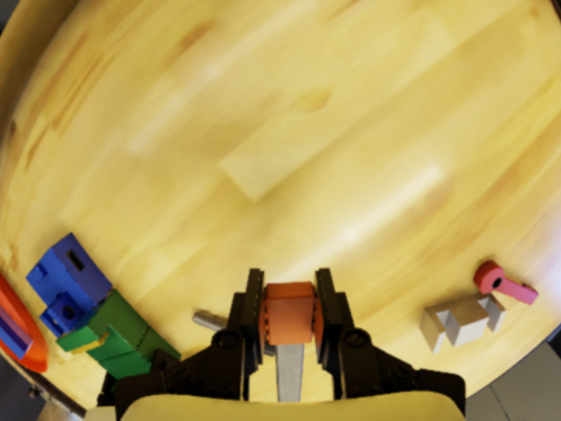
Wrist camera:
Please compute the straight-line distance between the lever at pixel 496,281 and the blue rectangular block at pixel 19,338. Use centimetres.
61.6 cm
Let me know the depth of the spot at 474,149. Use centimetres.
16.1 cm
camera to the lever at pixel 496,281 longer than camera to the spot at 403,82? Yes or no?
Yes
